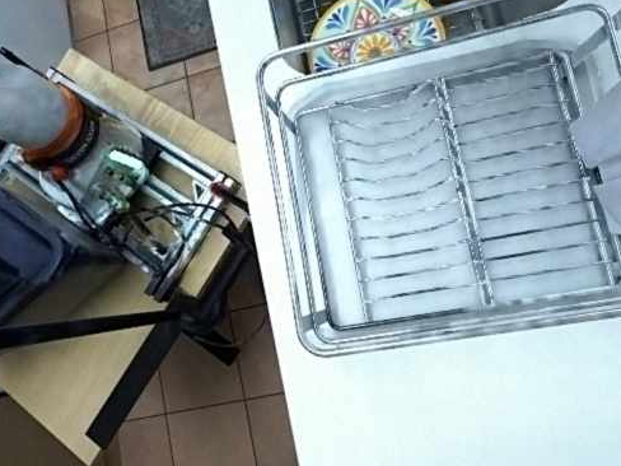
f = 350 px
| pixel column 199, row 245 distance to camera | 27.5 in |
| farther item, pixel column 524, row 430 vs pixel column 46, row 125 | pixel column 46, row 125 |
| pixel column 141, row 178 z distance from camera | 27.5 in |
